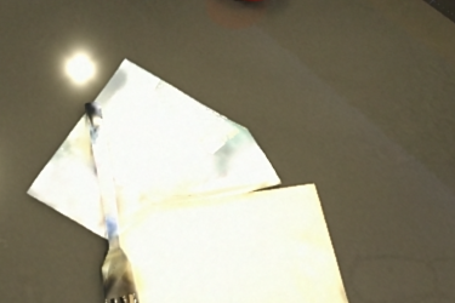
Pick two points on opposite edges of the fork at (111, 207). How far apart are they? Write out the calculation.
Actual size ~ 15.8 cm
Endpoints: (98, 101), (122, 296)
Apparent size = sqrt((122 - 98)**2 + (296 - 101)**2) = 196 px
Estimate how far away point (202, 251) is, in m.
0.35
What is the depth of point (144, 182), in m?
0.36
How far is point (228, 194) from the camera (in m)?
0.37
